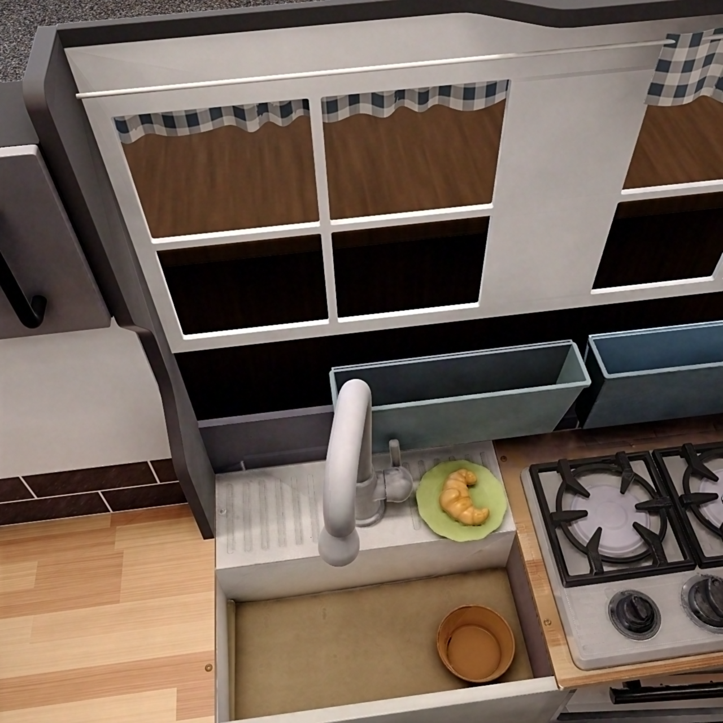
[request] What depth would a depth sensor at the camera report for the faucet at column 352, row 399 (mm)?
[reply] Approximately 618mm.
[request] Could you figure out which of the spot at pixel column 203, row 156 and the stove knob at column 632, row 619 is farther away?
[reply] The spot at pixel column 203, row 156.
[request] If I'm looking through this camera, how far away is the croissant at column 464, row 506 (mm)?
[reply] Approximately 798mm.
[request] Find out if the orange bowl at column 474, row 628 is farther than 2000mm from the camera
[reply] No.
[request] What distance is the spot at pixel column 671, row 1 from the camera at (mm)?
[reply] Approximately 451mm.
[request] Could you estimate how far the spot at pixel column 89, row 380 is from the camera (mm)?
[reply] Approximately 653mm.
